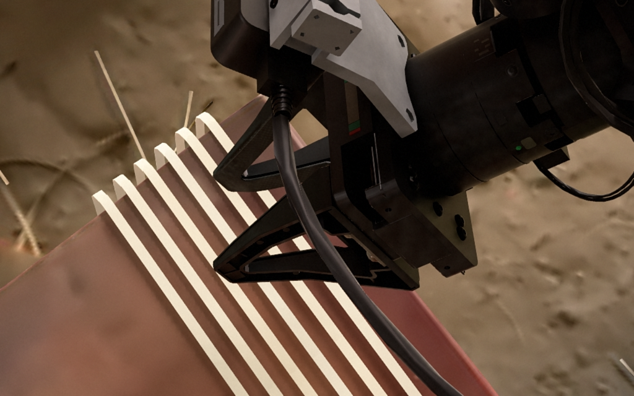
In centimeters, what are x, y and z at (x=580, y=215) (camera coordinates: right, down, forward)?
(23.5, 1.5, 117.4)

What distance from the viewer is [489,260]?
1152 millimetres

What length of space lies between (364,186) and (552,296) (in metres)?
0.676

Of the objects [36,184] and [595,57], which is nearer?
[595,57]

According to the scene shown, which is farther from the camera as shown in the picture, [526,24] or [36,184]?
[36,184]

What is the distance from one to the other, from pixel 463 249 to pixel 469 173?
0.030 metres

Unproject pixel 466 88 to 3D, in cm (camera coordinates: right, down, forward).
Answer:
(5.6, -4.1, 49.0)

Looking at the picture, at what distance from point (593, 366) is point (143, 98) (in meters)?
0.460

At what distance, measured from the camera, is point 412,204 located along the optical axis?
18.99 inches

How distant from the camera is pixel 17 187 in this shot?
1137 mm

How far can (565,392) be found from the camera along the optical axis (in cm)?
111.9

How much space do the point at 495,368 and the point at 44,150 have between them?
0.434 metres

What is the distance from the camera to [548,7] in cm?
45.5

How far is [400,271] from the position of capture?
0.521 metres

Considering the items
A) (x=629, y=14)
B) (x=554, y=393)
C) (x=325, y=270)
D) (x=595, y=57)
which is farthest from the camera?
(x=554, y=393)

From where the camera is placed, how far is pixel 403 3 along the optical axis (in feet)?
4.029

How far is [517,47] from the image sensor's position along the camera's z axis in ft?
1.626

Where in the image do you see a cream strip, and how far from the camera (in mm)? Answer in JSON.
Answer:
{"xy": [309, 301], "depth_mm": 624}
